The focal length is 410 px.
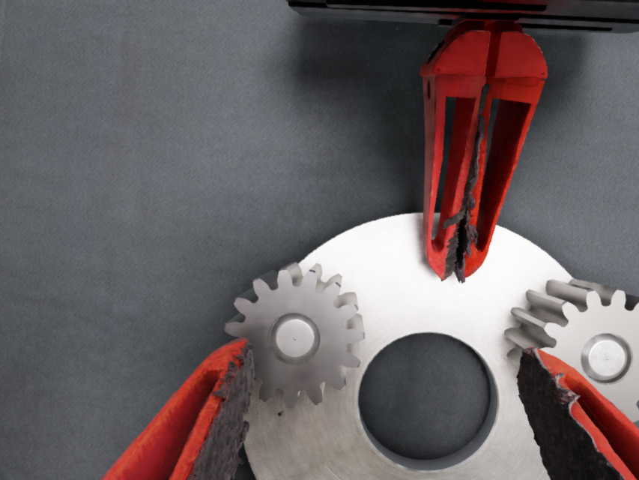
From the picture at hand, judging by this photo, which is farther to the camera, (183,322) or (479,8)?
(183,322)

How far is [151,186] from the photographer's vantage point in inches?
6.31

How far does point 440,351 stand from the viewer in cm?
15.4

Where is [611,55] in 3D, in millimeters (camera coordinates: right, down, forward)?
(109, -69, 147)

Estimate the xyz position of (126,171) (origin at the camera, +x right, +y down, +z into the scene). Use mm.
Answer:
(-72, -26, 161)

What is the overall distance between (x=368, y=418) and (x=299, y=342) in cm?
5.5

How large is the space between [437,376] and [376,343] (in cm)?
2.9

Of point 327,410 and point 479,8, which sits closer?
point 479,8

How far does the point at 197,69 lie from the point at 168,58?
0.011 metres

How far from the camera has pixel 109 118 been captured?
161 millimetres

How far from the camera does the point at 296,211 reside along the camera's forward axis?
0.513 ft

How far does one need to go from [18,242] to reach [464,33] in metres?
0.172

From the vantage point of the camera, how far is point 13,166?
0.164 m

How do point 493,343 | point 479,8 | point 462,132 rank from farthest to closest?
point 493,343
point 462,132
point 479,8

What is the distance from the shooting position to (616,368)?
11.7 cm

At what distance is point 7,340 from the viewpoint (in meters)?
0.166

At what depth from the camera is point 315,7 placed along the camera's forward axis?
0.112 metres
